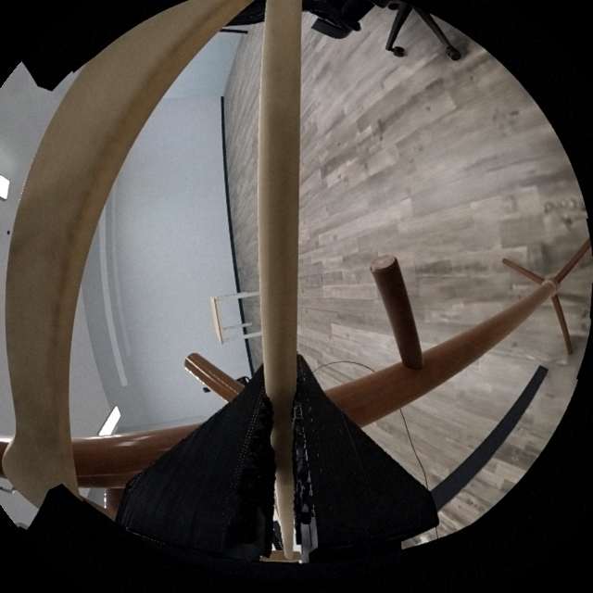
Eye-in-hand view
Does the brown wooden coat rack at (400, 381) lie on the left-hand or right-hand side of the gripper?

right

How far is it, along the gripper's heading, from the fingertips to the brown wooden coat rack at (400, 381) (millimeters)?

29

